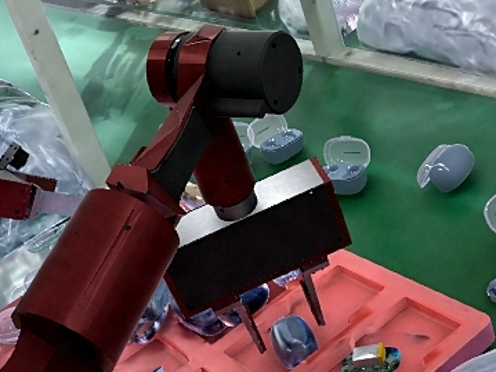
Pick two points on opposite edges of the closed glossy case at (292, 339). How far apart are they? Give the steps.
True size ≈ 4.0 cm
Edges: (273, 350), (311, 330)
Apparent size = √((311 − 273)² + (350 − 330)²) = 43 px
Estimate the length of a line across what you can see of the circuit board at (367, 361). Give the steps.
True size ≈ 5.4 cm
Edges: (341, 366), (400, 356)
Apparent size = √((400 − 341)² + (366 − 356)²) = 60 px
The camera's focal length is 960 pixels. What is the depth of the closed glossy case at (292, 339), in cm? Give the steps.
Depth = focal length × true size / apparent size = 960 × 4.0 / 43 = 89.3 cm
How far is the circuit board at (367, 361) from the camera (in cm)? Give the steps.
Depth = focal length × true size / apparent size = 960 × 5.4 / 60 = 86.4 cm
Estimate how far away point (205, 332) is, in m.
0.96
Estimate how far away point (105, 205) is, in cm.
60.8
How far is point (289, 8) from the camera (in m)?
1.73
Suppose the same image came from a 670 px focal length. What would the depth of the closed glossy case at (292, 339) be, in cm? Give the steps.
Depth = focal length × true size / apparent size = 670 × 4.0 / 43 = 62.3 cm
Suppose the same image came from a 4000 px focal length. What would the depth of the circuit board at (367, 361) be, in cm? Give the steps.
Depth = focal length × true size / apparent size = 4000 × 5.4 / 60 = 360.0 cm
